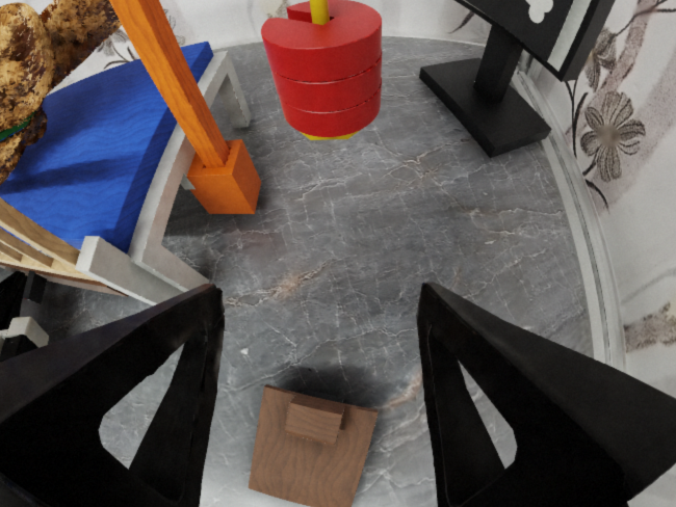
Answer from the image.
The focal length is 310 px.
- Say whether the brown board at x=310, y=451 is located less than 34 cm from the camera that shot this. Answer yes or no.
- Yes
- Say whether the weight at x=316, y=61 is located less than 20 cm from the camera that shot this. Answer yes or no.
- Yes
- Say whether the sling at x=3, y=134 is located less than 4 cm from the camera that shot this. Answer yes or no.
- No
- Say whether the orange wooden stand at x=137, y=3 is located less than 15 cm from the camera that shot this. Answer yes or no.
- Yes
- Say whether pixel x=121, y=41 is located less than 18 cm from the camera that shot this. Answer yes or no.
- No
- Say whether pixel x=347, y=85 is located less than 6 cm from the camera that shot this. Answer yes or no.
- No
